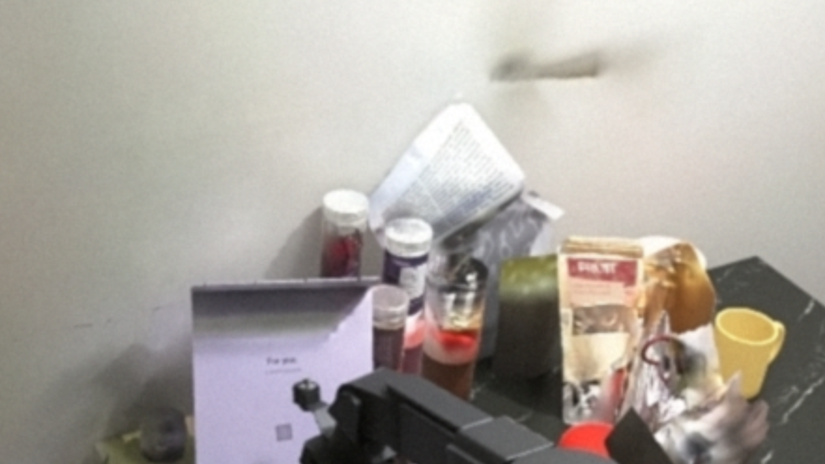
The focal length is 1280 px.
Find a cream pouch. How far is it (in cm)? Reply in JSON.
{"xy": [612, 328], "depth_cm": 174.5}
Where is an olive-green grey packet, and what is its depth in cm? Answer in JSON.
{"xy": [535, 330], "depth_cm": 183.2}
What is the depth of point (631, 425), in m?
1.40
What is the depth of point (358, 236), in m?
1.66
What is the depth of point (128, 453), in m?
1.72
